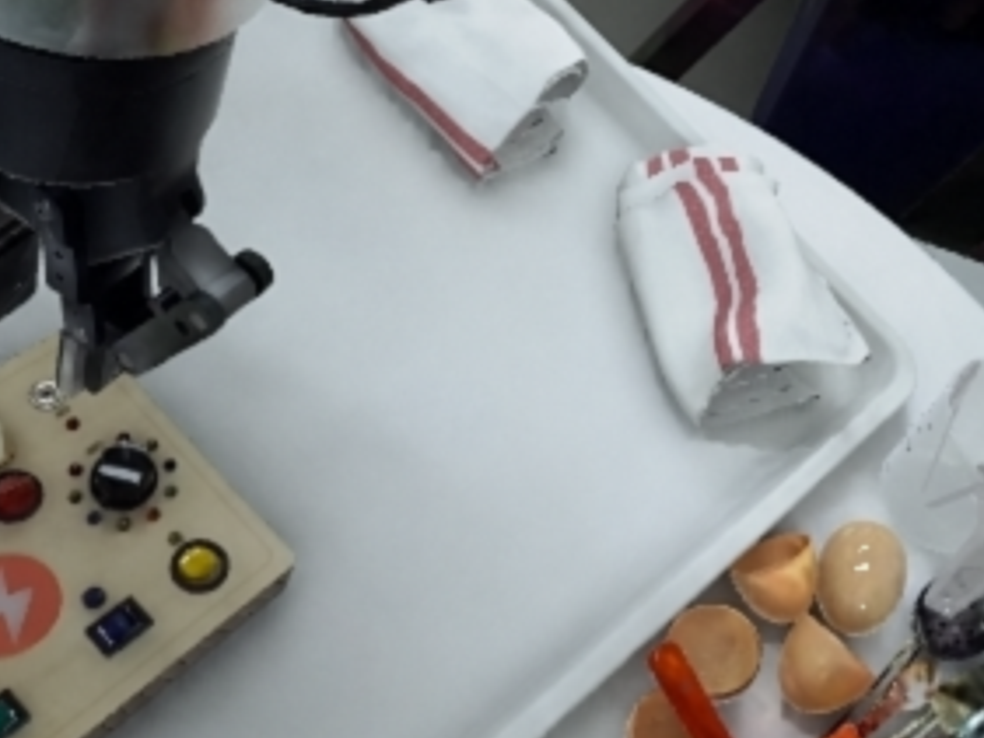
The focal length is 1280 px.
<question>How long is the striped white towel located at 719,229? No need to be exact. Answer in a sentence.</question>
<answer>Based on the photo, the length of the striped white towel located at 719,229 is estimated at 16 centimeters.</answer>
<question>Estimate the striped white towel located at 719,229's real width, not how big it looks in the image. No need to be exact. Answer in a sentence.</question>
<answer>The real width of the striped white towel located at 719,229 is roughly 10 centimeters.</answer>
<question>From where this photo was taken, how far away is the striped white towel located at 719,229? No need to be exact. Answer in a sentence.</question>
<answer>The distance between the camera and the striped white towel located at 719,229 comes out to 71 centimeters.</answer>
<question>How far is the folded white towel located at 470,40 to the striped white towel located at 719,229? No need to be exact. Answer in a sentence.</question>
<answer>From the folded white towel located at 470,40 to the striped white towel located at 719,229 it is 18 centimeters.</answer>
